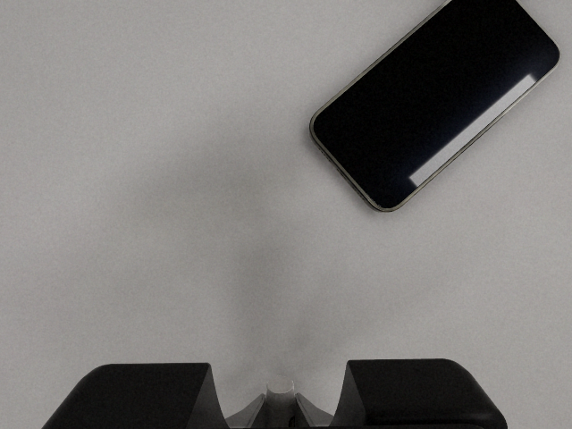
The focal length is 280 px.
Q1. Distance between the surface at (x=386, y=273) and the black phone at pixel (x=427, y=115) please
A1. That's roughly 96 millimetres.

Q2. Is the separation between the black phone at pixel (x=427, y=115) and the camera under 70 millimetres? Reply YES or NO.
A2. NO

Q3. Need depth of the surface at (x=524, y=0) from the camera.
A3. The depth is 175 millimetres.

